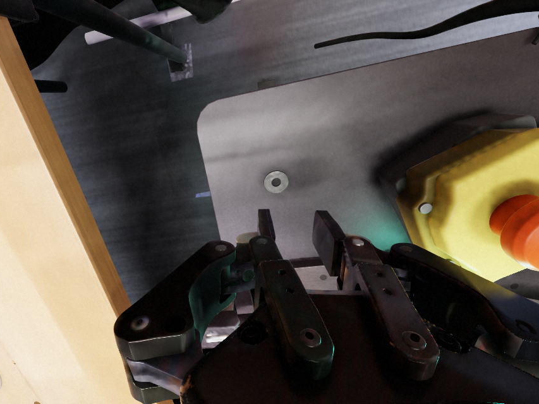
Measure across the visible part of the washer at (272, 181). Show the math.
Physical size: about 2.0 cm
Edges: (263, 181), (288, 181)
Apparent size = 288 - 263 = 25 px
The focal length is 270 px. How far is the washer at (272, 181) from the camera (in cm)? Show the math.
Depth = focal length * physical size / apparent size = 270 * 2.0 / 25 = 21.6 cm
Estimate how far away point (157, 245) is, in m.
1.249
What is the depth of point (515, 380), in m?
0.066
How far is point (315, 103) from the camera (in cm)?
19.6
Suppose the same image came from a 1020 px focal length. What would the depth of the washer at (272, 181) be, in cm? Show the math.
Depth = focal length * physical size / apparent size = 1020 * 2.0 / 25 = 81.6 cm
